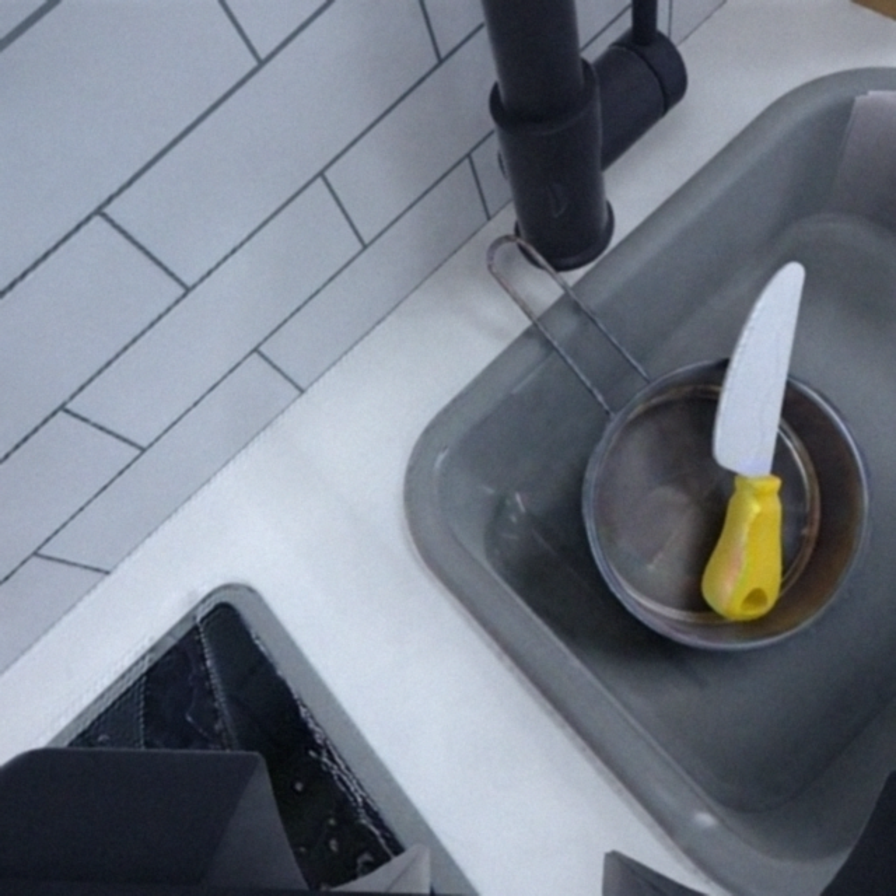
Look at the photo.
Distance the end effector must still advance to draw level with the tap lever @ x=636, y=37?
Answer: Approx. 14.0 centimeters
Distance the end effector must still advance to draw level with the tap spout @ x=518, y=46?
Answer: Approx. 9.3 centimeters
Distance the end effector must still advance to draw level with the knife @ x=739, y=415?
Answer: Approx. 12.2 centimeters
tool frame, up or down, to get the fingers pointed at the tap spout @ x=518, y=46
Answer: Up
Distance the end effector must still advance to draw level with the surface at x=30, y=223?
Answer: Approx. 5.4 centimeters
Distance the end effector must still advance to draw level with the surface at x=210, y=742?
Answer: Approx. 6.8 centimeters
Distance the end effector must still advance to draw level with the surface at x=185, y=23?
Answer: Approx. 6.4 centimeters
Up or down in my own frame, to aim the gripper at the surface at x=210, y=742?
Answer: Down
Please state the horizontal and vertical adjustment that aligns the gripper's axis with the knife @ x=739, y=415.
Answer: Right 7.8 centimeters, up 6.2 centimeters
